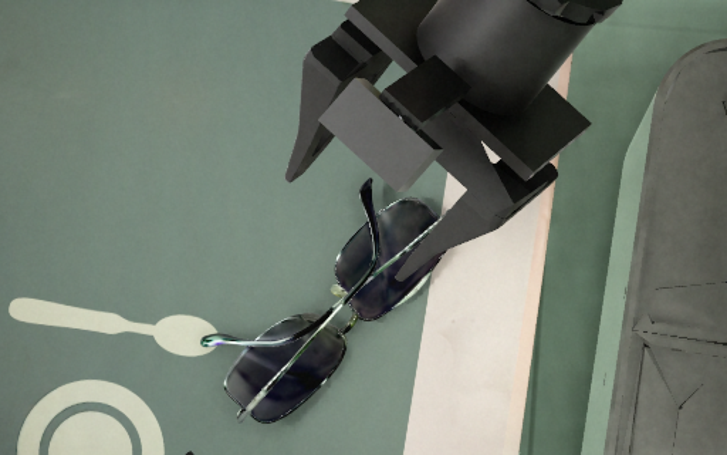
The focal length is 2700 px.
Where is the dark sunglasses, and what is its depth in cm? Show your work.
Pixel: (264, 374)
Endpoints: (227, 394), (427, 205)
Size in pixels = sqrt((427 - 227)^2 + (394 - 205)^2) = 275 px
True size: about 13.3 cm
Distance from the camera = focal length * true size / size in pixels = 2700 * 13.3 / 275 = 130.6 cm
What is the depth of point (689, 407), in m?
1.60
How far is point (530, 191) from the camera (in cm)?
113.2
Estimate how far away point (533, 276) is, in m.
1.30
